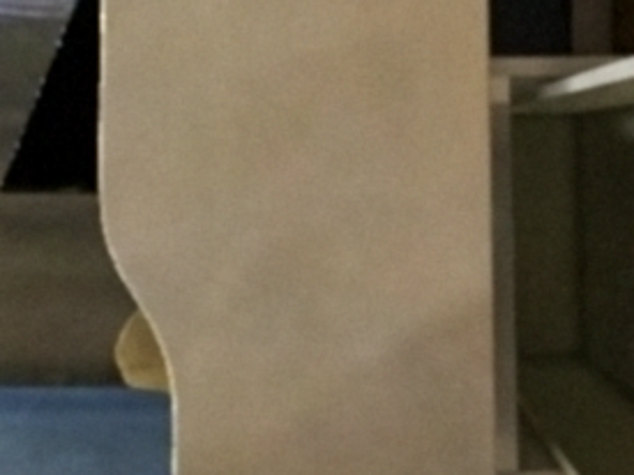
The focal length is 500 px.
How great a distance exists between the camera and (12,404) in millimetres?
1322

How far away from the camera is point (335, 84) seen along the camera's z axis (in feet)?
0.411

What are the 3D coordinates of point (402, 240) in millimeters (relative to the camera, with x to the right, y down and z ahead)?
(23, -1, 132)

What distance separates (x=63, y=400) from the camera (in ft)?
4.304

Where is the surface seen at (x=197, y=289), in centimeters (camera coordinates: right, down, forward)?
(-3.0, 1.1, 13.6)

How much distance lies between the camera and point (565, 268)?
1.994ft

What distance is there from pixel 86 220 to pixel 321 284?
108.0 cm

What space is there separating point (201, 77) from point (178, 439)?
0.093m

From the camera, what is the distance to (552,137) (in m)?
0.579

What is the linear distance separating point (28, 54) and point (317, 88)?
1.168m

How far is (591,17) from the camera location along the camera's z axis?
103.0 centimetres

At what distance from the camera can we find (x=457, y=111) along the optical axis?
0.126m

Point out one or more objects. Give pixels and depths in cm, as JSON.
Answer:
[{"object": "light beige panel", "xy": [247, 238], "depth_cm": 13.3}]

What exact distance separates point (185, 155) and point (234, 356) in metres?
0.053

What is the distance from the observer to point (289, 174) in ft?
0.427
